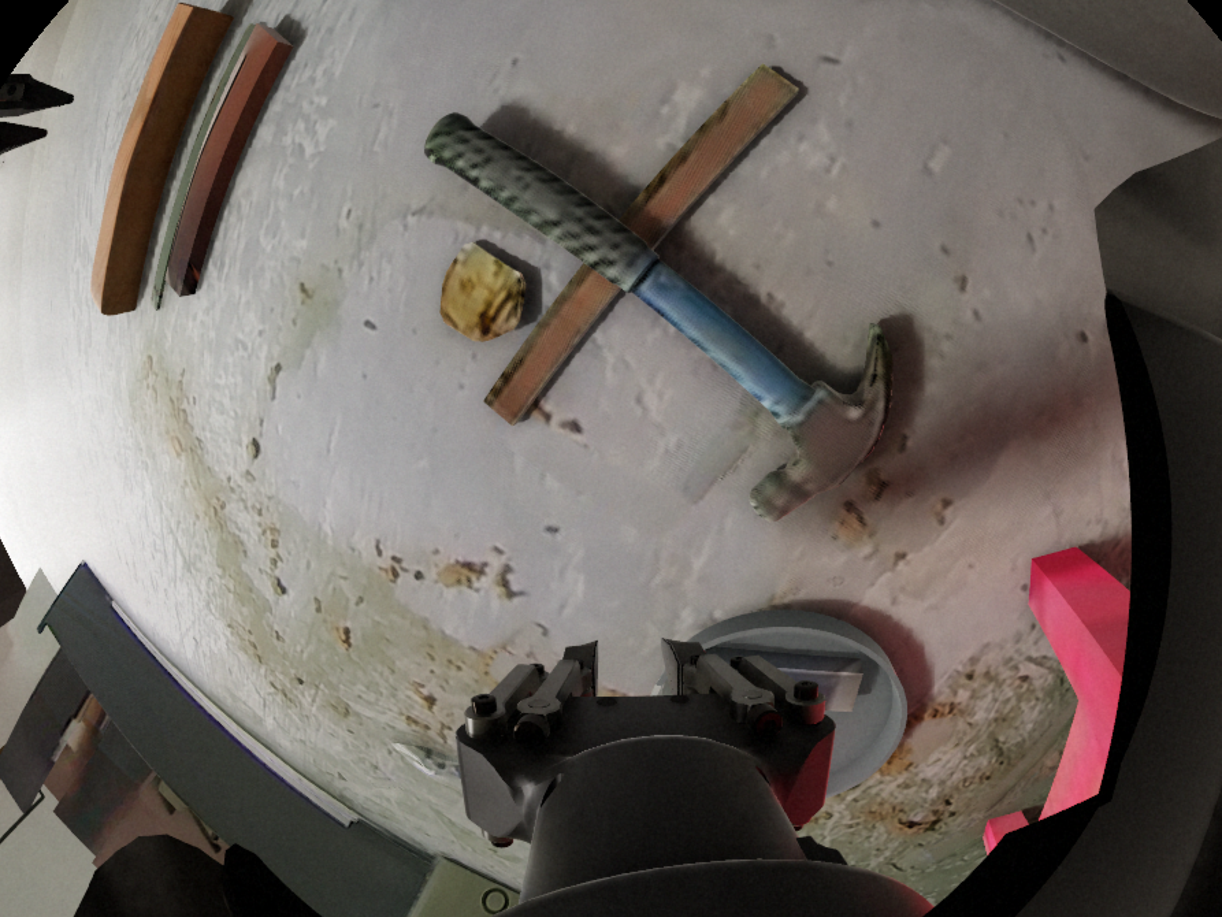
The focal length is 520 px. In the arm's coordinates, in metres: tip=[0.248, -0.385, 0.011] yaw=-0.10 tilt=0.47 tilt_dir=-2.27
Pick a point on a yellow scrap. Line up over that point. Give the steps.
Yellow scrap: pixel (487, 292)
Spot straight below the gripper: (662, 557)
Offset right in the picture: about -0.096 m
Offset up in the picture: about 0.152 m
Picture right, in the arm's axes = (cos(yaw), sin(yaw)) = (cos(-0.10), sin(-0.10)) = (0.995, -0.100)
Picture up, in the arm's axes = (-sin(yaw), cos(yaw)) = (0.100, 0.995)
Move = offset right * picture right + offset up * picture up = -0.096 * (0.995, -0.100) + 0.152 * (0.100, 0.995) = (-0.080, 0.161) m
Target = tip + move = (0.248, -0.385) + (-0.080, 0.161) = (0.168, -0.224) m
Distance to move = sqrt((-0.080)^2 + 0.161^2) = 0.180 m
Lined up before moving (within 0.02 m)? 0.180 >= 0.02, so no
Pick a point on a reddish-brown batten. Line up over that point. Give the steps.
Reddish-brown batten: pixel (199, 222)
Spot straight below the gripper: (662, 557)
Offset right in the picture: about -0.366 m
Offset up in the picture: about 0.250 m
Picture right, in the arm's axes = (cos(yaw), sin(yaw)) = (cos(-0.10), sin(-0.10)) = (0.995, -0.100)
Picture up, in the arm's axes = (-sin(yaw), cos(yaw)) = (0.100, 0.995)
Move = offset right * picture right + offset up * picture up = -0.366 * (0.995, -0.100) + 0.250 * (0.100, 0.995) = (-0.339, 0.285) m
Target = tip + move = (0.248, -0.385) + (-0.339, 0.285) = (-0.091, -0.100) m
Distance to move = sqrt((-0.339)^2 + 0.285^2) = 0.443 m
Lined up before moving (within 0.02 m)? 0.443 >= 0.02, so no
